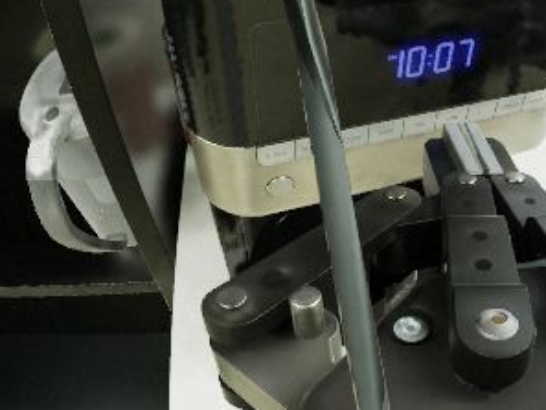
- Point 228,350 — depth in m?
= 0.094
- How far is point 228,350 located from point 412,256 in m?
= 0.049
- Is point 412,256 in excess of 0.2 m from the lens?
= no
- Distance of point 63,309 from the lens in m?
= 1.239
- Which sits further from the lens, point 418,232 or point 10,374?
= point 10,374
